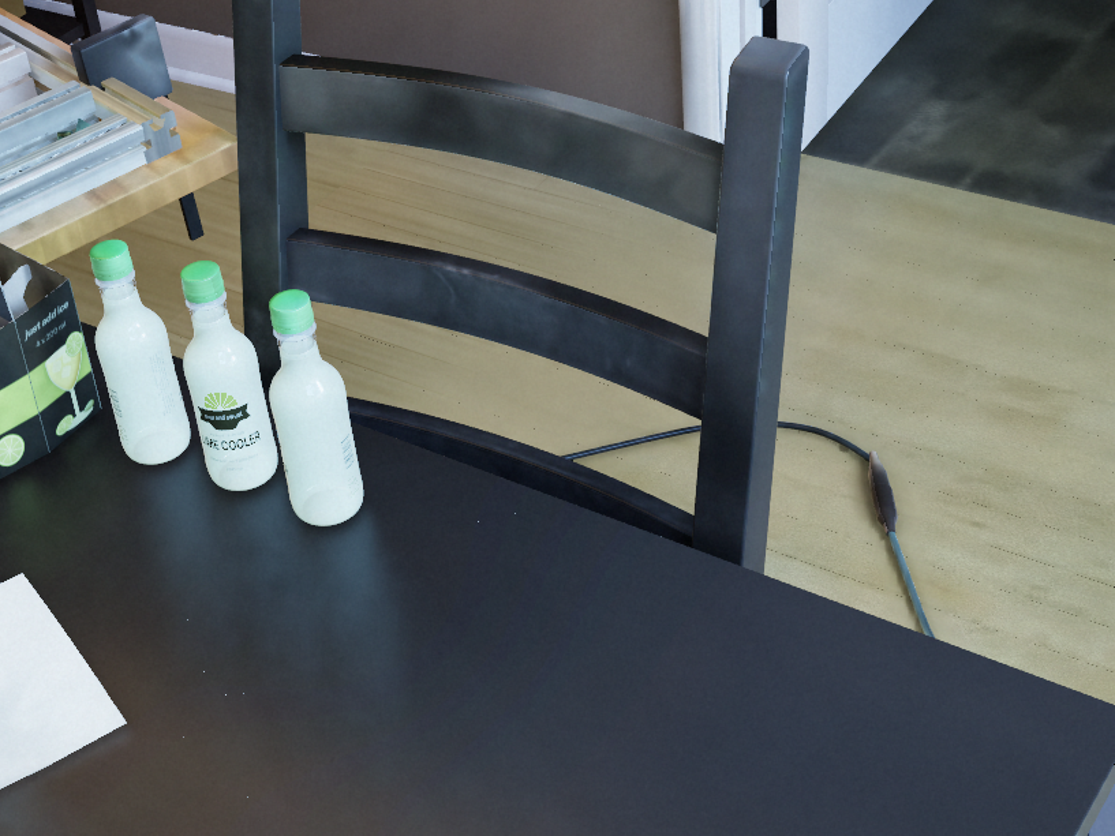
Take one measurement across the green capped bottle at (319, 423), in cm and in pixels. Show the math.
Physical size ≈ 4.6 cm
Edge pixels: (277, 431), (349, 418)
Apparent size = sqrt((349 - 277)^2 + (431 - 418)^2) = 73 px
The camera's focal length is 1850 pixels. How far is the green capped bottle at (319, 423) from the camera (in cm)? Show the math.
Depth = focal length * physical size / apparent size = 1850 * 4.6 / 73 = 116.6 cm
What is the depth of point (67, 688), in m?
1.102
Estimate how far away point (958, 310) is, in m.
2.555
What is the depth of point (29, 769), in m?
1.049
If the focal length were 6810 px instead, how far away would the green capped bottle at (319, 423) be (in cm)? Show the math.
Depth = focal length * physical size / apparent size = 6810 * 4.6 / 73 = 429.1 cm
